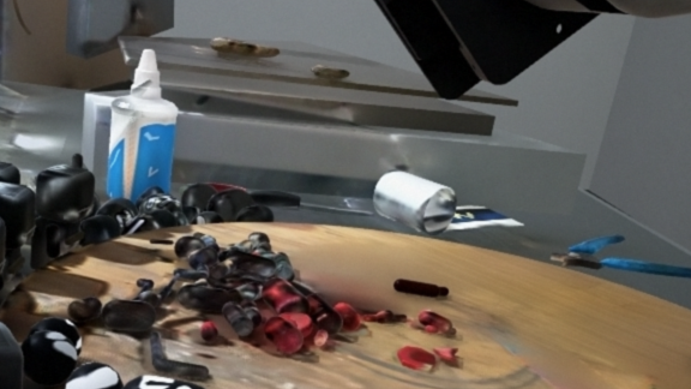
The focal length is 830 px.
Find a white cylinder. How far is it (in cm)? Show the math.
Position in the image: (407, 197)
Opposite edges: (440, 233), (454, 191)
Size in the image = √((454 − 440)² + (233 − 191)²) = 44 px
Physical size ≈ 3.3 cm
Depth = focal length × physical size ÷ size in the image = 830 × 3.3 ÷ 44 = 62.2 cm
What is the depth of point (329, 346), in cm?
36.6
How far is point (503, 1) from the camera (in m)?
0.293
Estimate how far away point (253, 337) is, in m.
0.364
